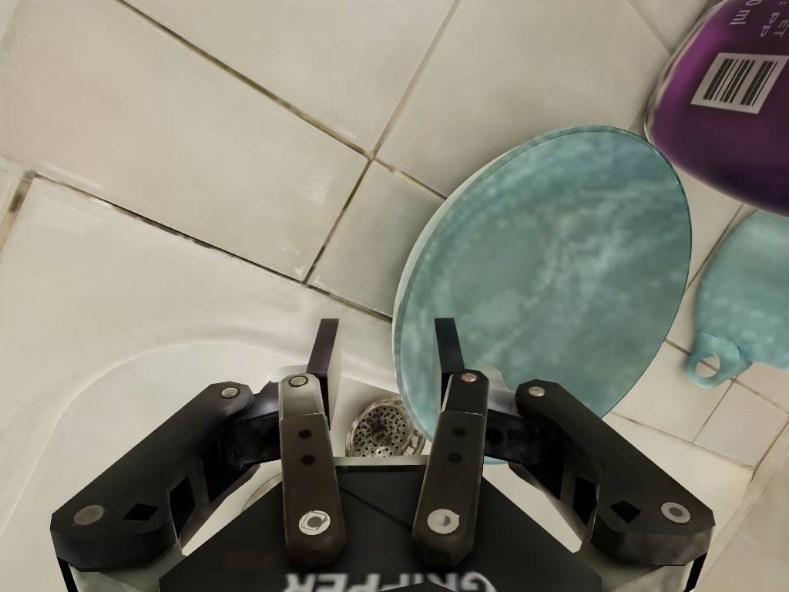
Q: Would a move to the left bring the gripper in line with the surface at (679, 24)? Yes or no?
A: no
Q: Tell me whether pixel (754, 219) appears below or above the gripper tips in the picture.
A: above
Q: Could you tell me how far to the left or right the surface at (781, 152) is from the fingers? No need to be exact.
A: right by 15 centimeters
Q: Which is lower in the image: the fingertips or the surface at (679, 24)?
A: the fingertips
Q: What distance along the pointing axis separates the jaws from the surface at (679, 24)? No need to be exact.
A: 10 centimeters
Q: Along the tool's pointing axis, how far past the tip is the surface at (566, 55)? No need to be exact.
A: 7 centimeters
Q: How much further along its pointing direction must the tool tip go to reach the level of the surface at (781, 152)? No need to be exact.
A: 3 centimeters
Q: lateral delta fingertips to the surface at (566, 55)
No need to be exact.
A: right by 8 centimeters
